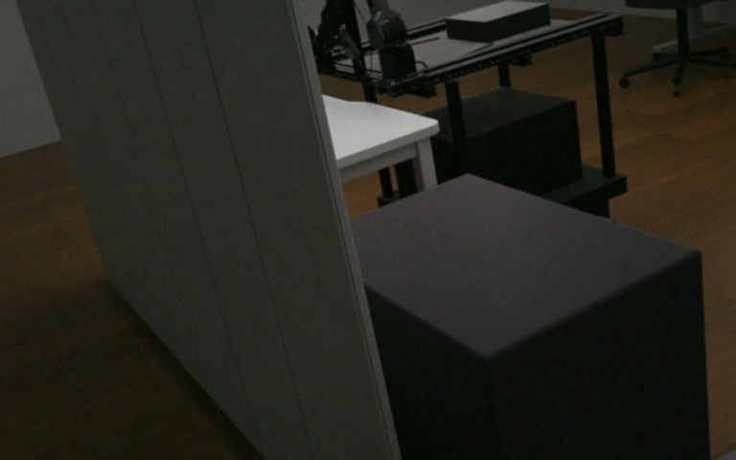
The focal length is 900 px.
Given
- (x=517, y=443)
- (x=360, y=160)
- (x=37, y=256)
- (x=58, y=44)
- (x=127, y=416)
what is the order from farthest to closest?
(x=37, y=256)
(x=58, y=44)
(x=127, y=416)
(x=360, y=160)
(x=517, y=443)

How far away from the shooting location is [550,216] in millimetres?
1885

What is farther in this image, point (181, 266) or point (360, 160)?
point (181, 266)

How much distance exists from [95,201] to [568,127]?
1.69 meters

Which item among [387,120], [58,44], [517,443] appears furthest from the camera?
[58,44]

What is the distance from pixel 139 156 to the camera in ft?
7.83

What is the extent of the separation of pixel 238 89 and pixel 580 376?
2.516ft

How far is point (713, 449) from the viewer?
205.5cm

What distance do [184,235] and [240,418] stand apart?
0.54 metres

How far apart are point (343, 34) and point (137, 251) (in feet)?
3.12

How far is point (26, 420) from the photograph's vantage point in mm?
2738

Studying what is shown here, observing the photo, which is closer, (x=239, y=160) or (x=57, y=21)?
(x=239, y=160)

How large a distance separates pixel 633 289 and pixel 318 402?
64.1cm

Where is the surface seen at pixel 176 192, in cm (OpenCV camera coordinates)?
(-46.1, -9.1, 217.0)

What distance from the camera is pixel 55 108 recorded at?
10.903 ft

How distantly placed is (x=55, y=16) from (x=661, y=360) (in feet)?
6.69

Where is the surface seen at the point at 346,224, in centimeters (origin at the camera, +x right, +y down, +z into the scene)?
(-3.3, -0.8, 138.0)

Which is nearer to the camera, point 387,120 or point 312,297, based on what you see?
point 312,297

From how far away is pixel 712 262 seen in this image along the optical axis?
112.92 inches

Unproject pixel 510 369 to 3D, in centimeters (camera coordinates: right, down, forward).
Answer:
(23.0, 22.5, 145.5)

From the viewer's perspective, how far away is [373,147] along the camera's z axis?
2153 millimetres

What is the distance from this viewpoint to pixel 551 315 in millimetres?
1507

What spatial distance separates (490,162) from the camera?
285.2 cm
